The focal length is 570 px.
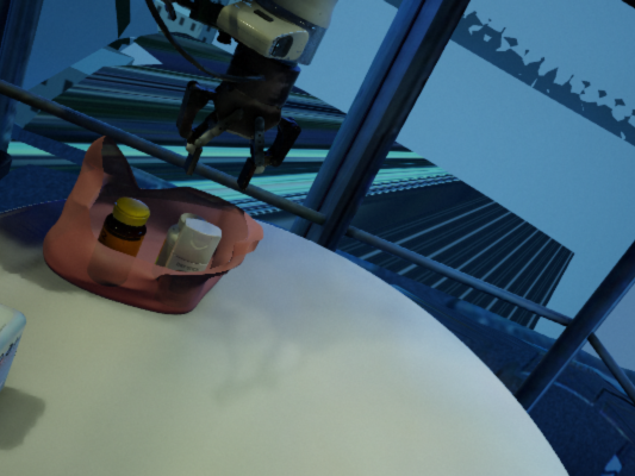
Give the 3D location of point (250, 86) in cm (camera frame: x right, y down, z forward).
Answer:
(-7.2, -16.5, 62.5)

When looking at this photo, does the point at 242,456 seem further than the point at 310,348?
No

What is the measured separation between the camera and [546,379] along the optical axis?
1.818m

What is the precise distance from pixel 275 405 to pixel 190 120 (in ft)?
1.130

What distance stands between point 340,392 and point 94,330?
0.315 metres

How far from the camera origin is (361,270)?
1.089m

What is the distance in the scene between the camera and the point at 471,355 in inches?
39.76

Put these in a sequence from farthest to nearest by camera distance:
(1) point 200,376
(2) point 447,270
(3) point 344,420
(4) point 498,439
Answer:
(2) point 447,270
(4) point 498,439
(3) point 344,420
(1) point 200,376

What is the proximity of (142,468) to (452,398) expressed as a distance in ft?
1.629

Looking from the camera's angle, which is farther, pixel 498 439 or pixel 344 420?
pixel 498 439

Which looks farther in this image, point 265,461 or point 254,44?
point 265,461

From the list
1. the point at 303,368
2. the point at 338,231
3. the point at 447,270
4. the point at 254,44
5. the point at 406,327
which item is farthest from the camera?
the point at 447,270

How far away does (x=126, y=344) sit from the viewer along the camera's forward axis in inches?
25.79

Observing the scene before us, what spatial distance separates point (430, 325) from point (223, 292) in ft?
1.338

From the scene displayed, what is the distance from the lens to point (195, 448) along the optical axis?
22.82 inches

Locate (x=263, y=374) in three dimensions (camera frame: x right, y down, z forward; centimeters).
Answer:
(-6.7, 17.0, 71.8)

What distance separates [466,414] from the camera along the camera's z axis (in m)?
0.847

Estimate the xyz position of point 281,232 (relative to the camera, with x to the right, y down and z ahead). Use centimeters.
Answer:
(-6.6, -1.0, 106.7)

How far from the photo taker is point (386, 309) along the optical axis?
1005 mm

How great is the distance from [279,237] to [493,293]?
93.3 centimetres

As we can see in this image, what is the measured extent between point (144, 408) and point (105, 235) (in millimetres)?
214

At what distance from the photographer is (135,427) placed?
568 millimetres

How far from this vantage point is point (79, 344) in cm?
62.4
